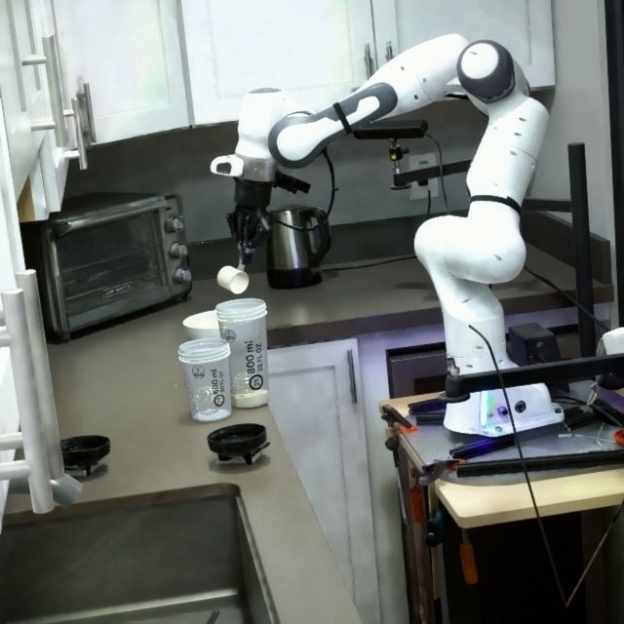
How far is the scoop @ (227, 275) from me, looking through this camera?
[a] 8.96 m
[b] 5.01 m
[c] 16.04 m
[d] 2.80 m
[d] 2.80 m

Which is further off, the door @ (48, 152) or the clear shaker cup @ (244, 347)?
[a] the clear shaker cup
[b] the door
[a] the clear shaker cup

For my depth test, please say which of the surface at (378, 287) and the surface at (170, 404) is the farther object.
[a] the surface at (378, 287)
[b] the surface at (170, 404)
[a] the surface at (378, 287)

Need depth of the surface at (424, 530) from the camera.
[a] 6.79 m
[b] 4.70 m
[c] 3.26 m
[c] 3.26 m

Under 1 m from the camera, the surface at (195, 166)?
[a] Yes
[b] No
[b] No

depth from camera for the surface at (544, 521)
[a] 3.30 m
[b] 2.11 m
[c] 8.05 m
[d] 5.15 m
[a] 3.30 m

